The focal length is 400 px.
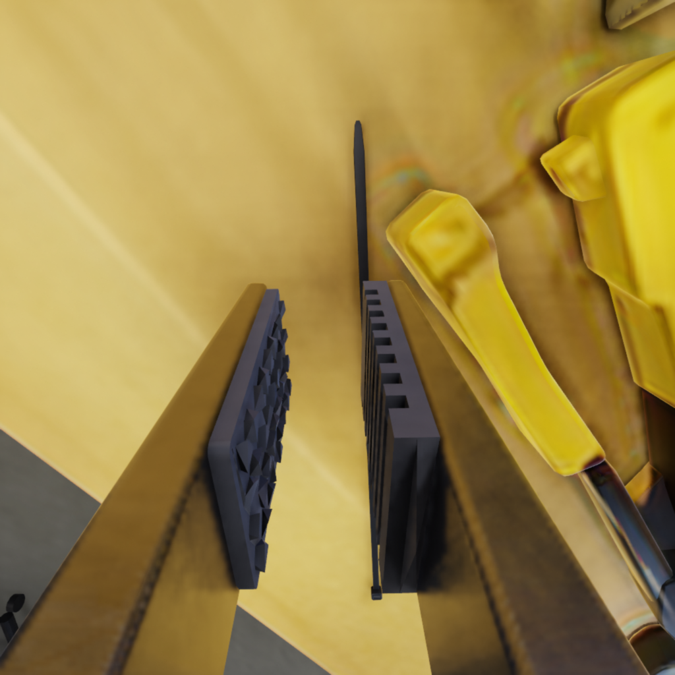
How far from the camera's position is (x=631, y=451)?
15.1cm

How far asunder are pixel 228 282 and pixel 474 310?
7.1 centimetres

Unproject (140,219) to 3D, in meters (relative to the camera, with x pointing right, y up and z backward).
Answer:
(-0.055, 0.033, -0.111)

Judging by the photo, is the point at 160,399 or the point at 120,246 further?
the point at 160,399

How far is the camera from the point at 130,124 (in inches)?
3.94

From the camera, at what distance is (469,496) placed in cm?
2.9

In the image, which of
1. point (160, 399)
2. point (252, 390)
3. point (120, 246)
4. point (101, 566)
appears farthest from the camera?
point (160, 399)

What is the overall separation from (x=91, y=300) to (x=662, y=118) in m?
0.150

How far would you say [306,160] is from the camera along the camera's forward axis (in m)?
0.104

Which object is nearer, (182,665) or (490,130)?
(182,665)

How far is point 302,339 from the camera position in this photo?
0.128 m

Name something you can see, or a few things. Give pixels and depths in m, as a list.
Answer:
- black zip tie (358,154): 0.101 m

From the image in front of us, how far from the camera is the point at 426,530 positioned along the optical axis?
40mm

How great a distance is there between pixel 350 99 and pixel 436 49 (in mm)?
22

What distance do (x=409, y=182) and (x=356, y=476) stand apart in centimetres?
10.9

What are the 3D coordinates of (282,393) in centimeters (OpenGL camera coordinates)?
(-0.9, -0.9, -6.4)

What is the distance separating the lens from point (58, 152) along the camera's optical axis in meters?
0.103

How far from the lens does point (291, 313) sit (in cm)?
12.4
